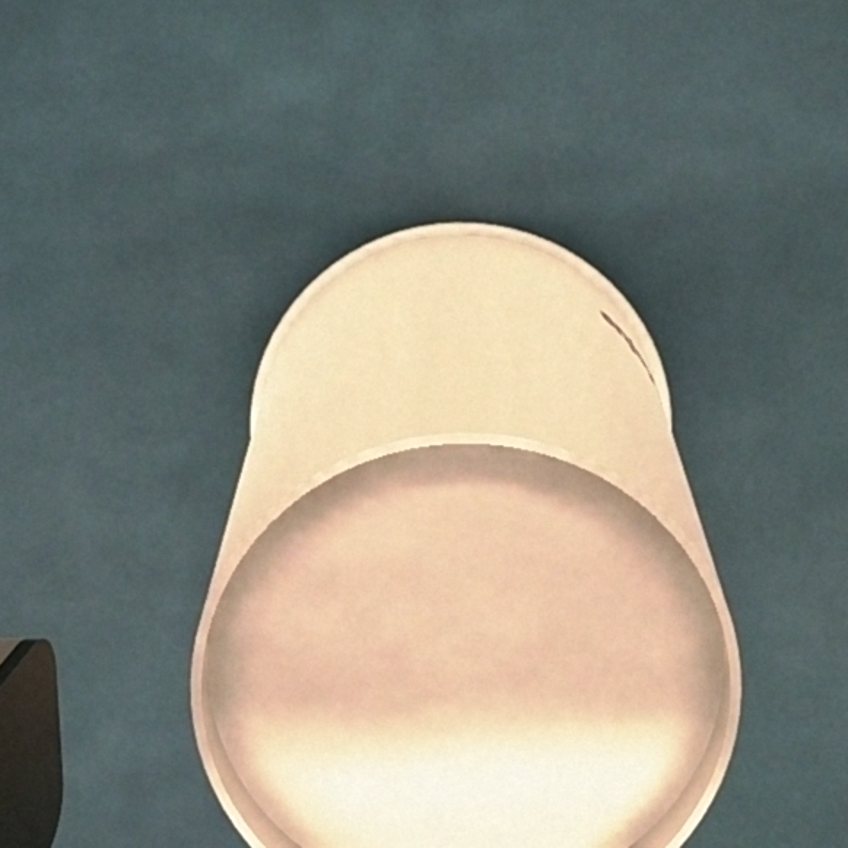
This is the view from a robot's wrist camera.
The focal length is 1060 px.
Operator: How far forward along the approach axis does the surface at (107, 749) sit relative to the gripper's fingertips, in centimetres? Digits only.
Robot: 7.9
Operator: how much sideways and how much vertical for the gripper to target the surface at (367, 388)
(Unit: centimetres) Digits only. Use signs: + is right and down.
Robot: [-1.2, -3.1]
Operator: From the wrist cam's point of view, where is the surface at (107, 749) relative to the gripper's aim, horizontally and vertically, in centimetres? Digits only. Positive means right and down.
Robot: [-6.8, +5.7]
